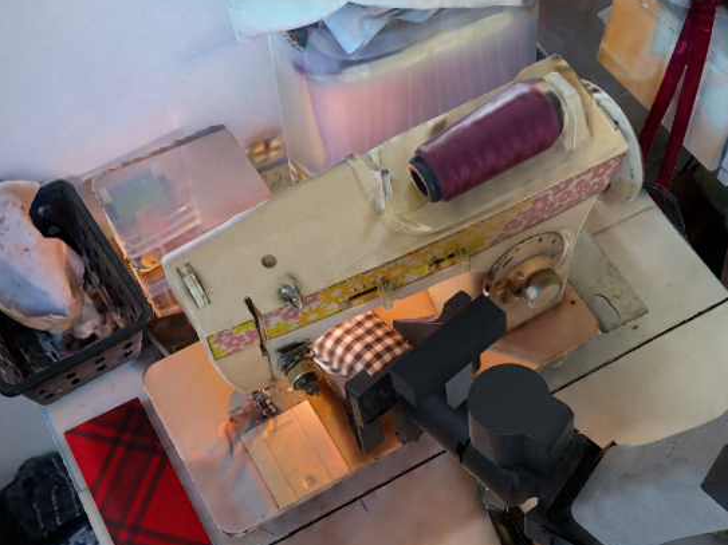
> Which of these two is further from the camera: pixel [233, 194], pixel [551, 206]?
pixel [233, 194]
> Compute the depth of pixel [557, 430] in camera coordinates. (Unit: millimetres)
700
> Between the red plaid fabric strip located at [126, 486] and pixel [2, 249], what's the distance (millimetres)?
237
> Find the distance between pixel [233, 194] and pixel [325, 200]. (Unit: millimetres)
274
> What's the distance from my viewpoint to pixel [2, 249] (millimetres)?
966
